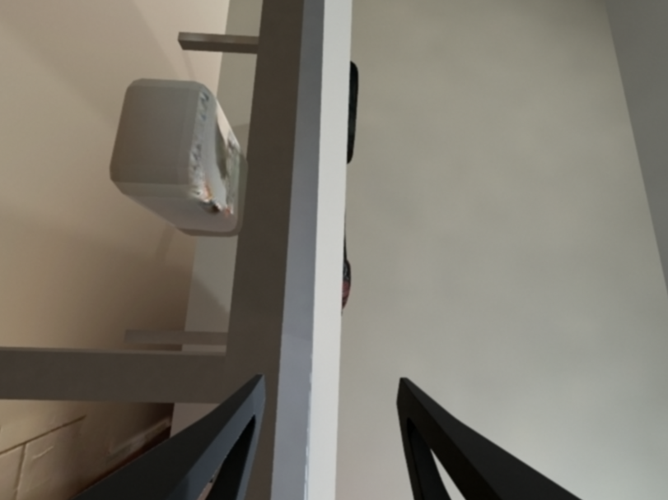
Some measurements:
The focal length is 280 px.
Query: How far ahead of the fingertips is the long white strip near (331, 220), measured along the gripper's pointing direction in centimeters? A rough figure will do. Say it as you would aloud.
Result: eight centimetres
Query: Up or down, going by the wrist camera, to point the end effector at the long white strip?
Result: up
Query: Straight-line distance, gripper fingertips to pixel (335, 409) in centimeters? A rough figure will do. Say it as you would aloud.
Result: six centimetres
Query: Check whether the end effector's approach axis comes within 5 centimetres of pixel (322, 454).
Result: no
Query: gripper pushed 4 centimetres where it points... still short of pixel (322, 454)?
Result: no
